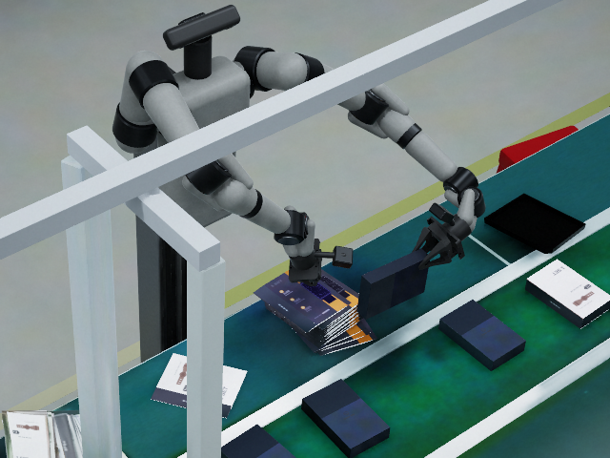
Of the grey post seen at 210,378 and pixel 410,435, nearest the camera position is the grey post seen at 210,378.
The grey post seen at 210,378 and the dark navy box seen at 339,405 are 0.86 meters apart.
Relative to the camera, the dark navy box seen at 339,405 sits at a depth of 3.22 meters.
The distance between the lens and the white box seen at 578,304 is 3.49 meters.
